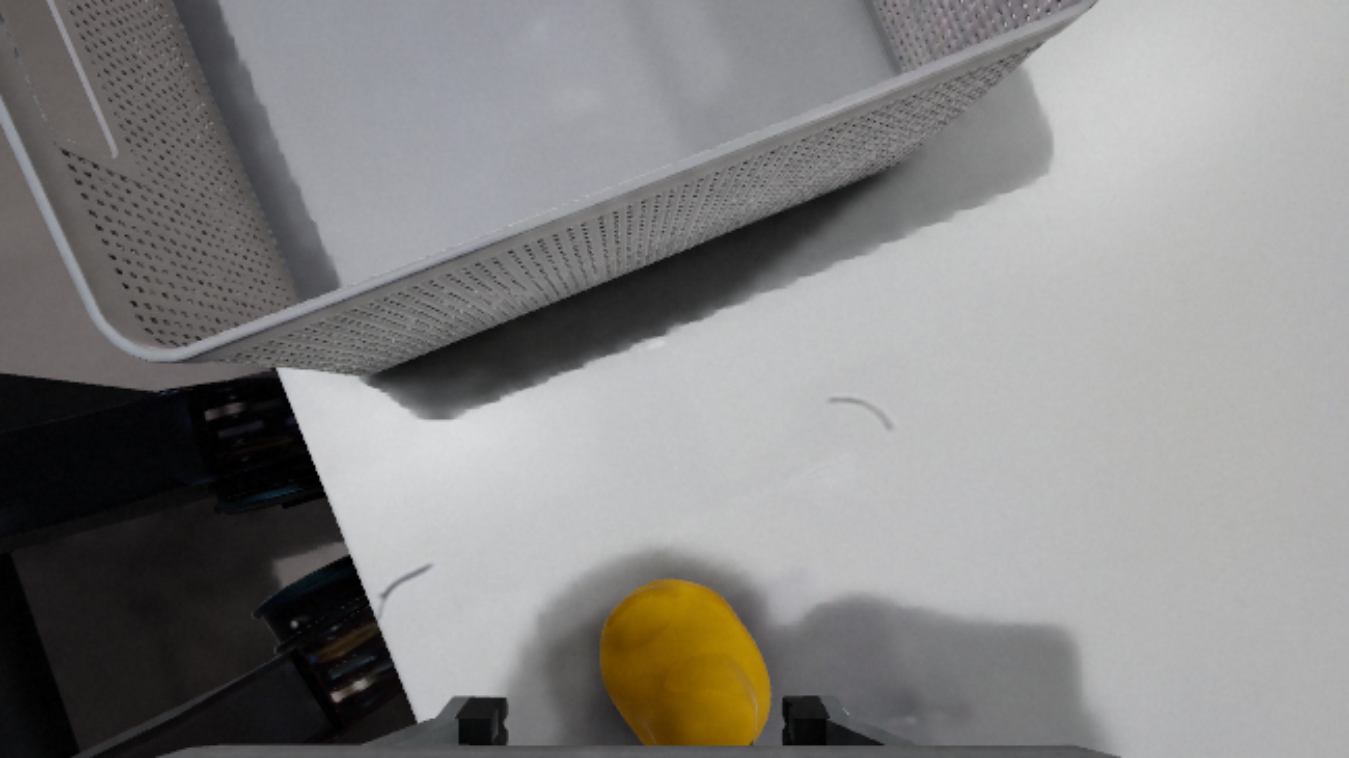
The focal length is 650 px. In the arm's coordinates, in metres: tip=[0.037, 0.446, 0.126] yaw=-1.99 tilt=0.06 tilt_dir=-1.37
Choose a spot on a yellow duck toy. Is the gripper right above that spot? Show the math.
Yellow duck toy: pixel (679, 628)
Where the gripper would land: (642, 631)
Offset right in the picture ≈ 0.017 m
Offset up in the picture ≈ 0.000 m
Picture right, in the arm's axes = (cos(yaw), sin(yaw)) = (cos(-1.99), sin(-1.99)) = (-0.407, -0.913)
Picture up, in the arm's axes = (-sin(yaw), cos(yaw)) = (0.913, -0.407)
Move = offset right × picture right + offset up × picture up = 0.017 × (-0.407, -0.913) + 0.000 × (0.913, -0.407) = (-0.007, -0.016) m
Goal = tip + move = (0.037, 0.446) + (-0.007, -0.016) = (0.030, 0.430) m
Length of the move = √((-0.007)² + (-0.016)²) = 0.017 m
Lined up (within 0.02 m)? 0.017 < 0.02, so yes
